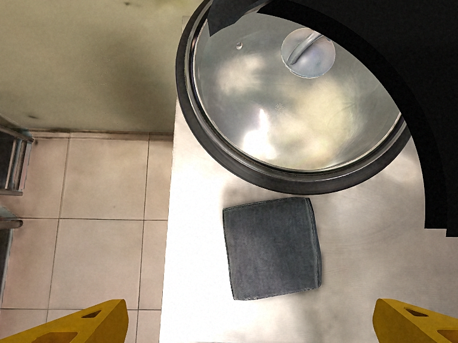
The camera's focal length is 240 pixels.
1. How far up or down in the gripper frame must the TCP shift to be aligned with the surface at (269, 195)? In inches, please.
3.6 in down
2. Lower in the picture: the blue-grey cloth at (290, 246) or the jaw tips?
The jaw tips
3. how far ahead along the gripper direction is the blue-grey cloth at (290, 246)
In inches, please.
About 9.6 in
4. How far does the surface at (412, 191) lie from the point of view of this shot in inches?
About 16.0 in
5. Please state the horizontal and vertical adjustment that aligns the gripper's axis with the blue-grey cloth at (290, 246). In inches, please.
3.4 in right; 6.1 in down
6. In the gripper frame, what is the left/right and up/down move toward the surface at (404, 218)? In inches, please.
10.9 in right; 4.9 in down
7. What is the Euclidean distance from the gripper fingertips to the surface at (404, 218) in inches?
About 16.2 in
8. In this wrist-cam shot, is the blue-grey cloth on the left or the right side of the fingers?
Right
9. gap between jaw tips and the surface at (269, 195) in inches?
About 12.3 in
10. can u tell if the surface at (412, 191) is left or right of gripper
Right
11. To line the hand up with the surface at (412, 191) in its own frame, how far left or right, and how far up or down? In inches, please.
11.7 in right; 3.4 in down
